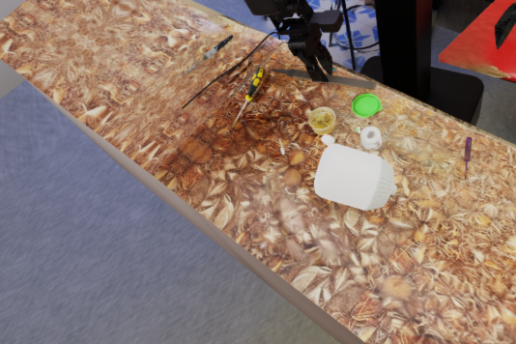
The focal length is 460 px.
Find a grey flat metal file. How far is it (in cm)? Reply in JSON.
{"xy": [339, 81], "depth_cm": 127.9}
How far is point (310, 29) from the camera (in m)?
1.116
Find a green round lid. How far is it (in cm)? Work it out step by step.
Position in the image: (369, 105)
Edge pixels: (352, 111), (378, 98)
Apparent size = sqrt((378 - 352)^2 + (111 - 98)^2) = 29 px
Physical size: about 7.6 cm
Distance = focal length * physical size / apparent size = 460 * 7.6 / 29 = 120.6 cm
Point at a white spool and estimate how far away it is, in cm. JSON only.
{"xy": [366, 137], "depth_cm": 114.8}
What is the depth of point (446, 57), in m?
1.677
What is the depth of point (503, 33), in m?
0.975
